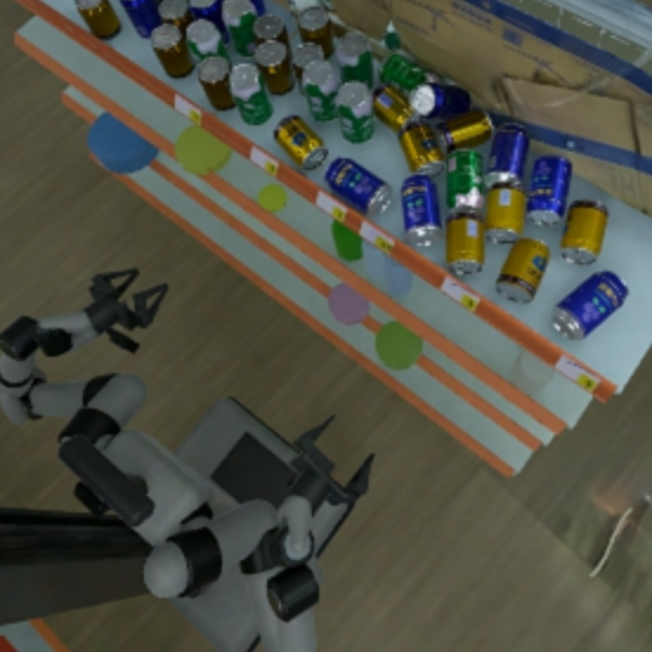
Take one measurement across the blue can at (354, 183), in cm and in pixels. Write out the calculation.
Actual span ≈ 12.4 cm
Edge pixels: (328, 166), (387, 205)
Span in pixels = √((387 - 328)² + (205 - 166)²) = 71 px
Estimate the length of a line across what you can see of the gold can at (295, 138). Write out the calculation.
Actual span ≈ 10.8 cm
Edge pixels: (278, 121), (321, 164)
Span in pixels = √((321 - 278)² + (164 - 121)²) = 61 px
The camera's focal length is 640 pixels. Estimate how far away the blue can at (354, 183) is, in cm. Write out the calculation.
Depth = focal length · actual span / span in pixels = 640 · 12.4 / 71 = 111.8 cm
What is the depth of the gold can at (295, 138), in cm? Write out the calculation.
Depth = focal length · actual span / span in pixels = 640 · 10.8 / 61 = 113.3 cm
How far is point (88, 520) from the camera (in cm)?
107.2
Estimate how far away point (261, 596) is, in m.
1.116
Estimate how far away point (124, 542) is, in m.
1.089
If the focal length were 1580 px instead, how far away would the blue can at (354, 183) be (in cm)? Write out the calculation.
Depth = focal length · actual span / span in pixels = 1580 · 12.4 / 71 = 275.9 cm
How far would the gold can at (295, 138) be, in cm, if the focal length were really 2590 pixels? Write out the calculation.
Depth = focal length · actual span / span in pixels = 2590 · 10.8 / 61 = 458.6 cm
